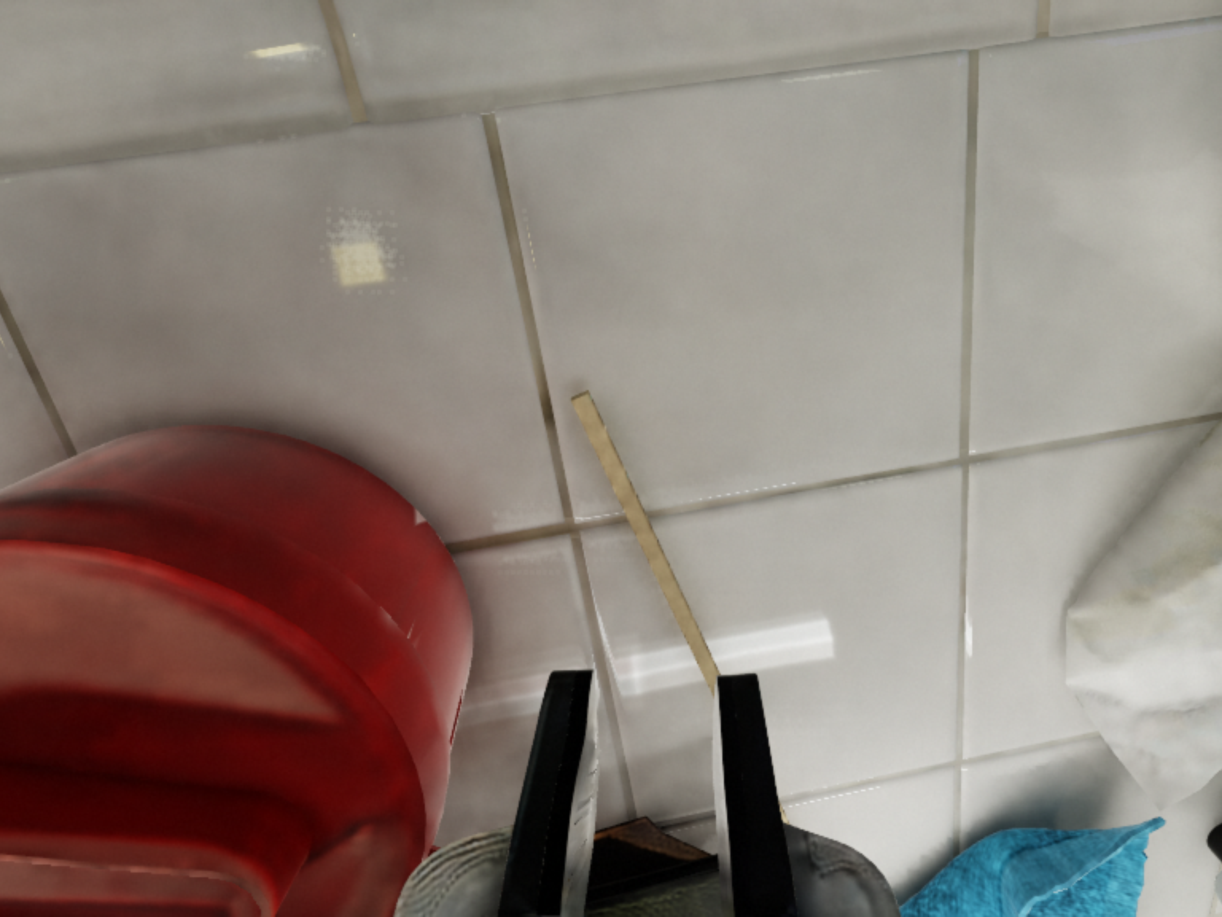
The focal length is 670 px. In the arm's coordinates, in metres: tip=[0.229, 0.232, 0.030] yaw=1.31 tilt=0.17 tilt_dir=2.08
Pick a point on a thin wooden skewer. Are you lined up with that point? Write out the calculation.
Thin wooden skewer: at (586, 417)
Spot straight below the gripper: (627, 517)
Offset right in the picture ≈ -0.010 m
Offset up in the picture ≈ 0.029 m
Picture right, in the arm's axes = (cos(yaw), sin(yaw)) = (cos(1.31), sin(1.31)) = (0.258, 0.966)
Picture up, in the arm's axes = (-sin(yaw), cos(yaw)) = (-0.966, 0.258)
Move = offset right * picture right + offset up * picture up = -0.010 * (0.258, 0.966) + 0.029 * (-0.966, 0.258) = (-0.031, -0.002) m
Target = tip + move = (0.229, 0.232) + (-0.031, -0.002) = (0.198, 0.230) m
Distance to move = sqrt((-0.031)^2 + (-0.002)^2) = 0.031 m
Lined up (within 0.02 m)? 0.031 >= 0.02, so no
